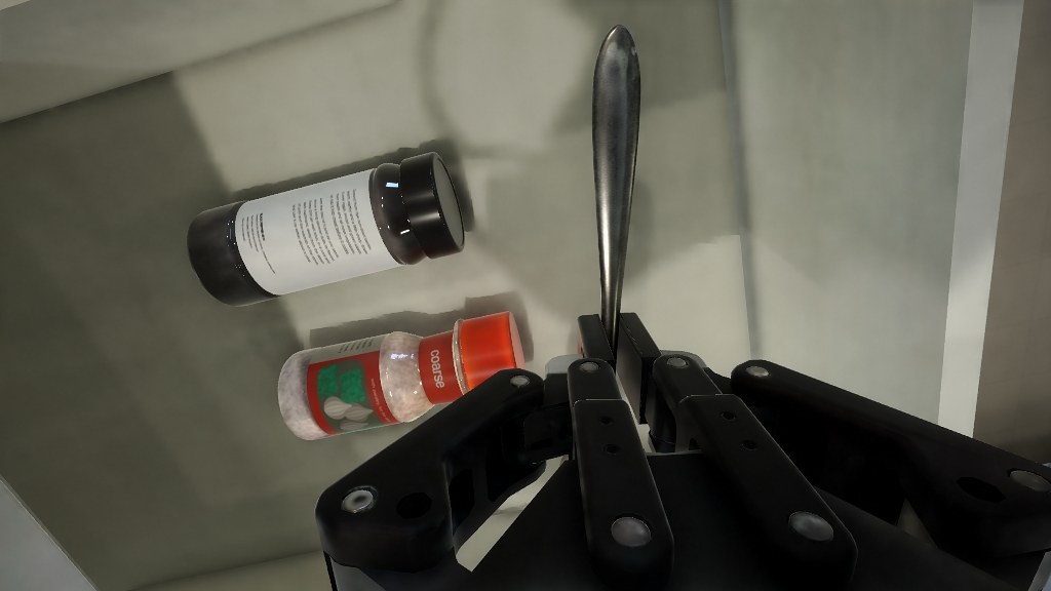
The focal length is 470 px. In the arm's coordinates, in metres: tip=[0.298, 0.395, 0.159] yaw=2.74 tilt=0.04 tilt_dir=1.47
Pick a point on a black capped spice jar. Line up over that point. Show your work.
Black capped spice jar: at (375, 213)
Spot straight below the gripper: (579, 268)
Error right in the image ≈ -0.086 m
Error up in the image ≈ 0.039 m
Image right, in the arm's axes = (cos(yaw), sin(yaw)) = (cos(2.74), sin(2.74)) = (-0.920, 0.391)
Image up, in the arm's axes = (-sin(yaw), cos(yaw)) = (-0.391, -0.920)
Move = error right · image right + error up · image up = -0.086 · (-0.920, 0.391) + 0.039 · (-0.391, -0.920) = (0.064, -0.070) m
Target = tip + move = (0.298, 0.395) + (0.064, -0.070) = (0.362, 0.325) m
Length of the move = √(0.064² + (-0.070)²) = 0.095 m
Already lined up (within 0.02 m)? 0.095 ≥ 0.02, so no
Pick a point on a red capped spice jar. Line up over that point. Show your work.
Red capped spice jar: at (350, 371)
Spot straight below the gripper: (579, 268)
Error right in the image ≈ -0.110 m
Error up in the image ≈ -0.034 m
Image right, in the arm's axes = (cos(yaw), sin(yaw)) = (cos(2.74), sin(2.74)) = (-0.920, 0.391)
Image up, in the arm's axes = (-sin(yaw), cos(yaw)) = (-0.391, -0.920)
Move = error right · image right + error up · image up = -0.110 · (-0.920, 0.391) + (-0.034) · (-0.391, -0.920) = (0.114, -0.012) m
Target = tip + move = (0.298, 0.395) + (0.114, -0.012) = (0.412, 0.383) m
Length of the move = √(0.114² + (-0.012)²) = 0.115 m
Already lined up (within 0.02 m)? 0.115 ≥ 0.02, so no
